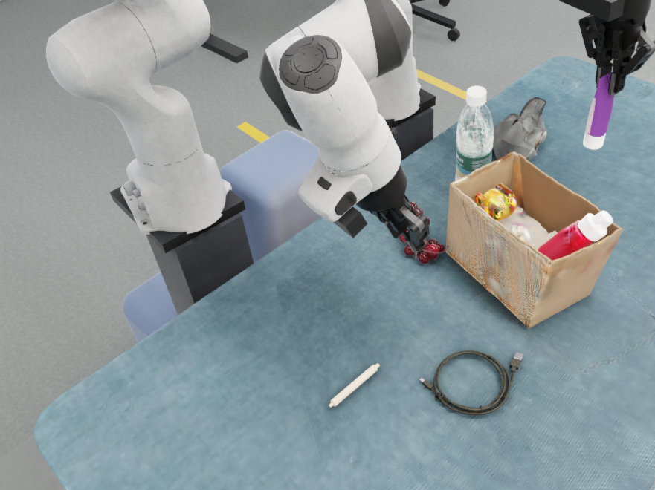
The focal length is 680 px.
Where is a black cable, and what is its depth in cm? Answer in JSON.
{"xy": [515, 363], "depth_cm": 100.3}
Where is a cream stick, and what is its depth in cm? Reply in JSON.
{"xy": [341, 396], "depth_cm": 97.5}
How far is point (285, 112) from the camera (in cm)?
77.5
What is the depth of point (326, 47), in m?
0.700
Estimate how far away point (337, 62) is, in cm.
69.3
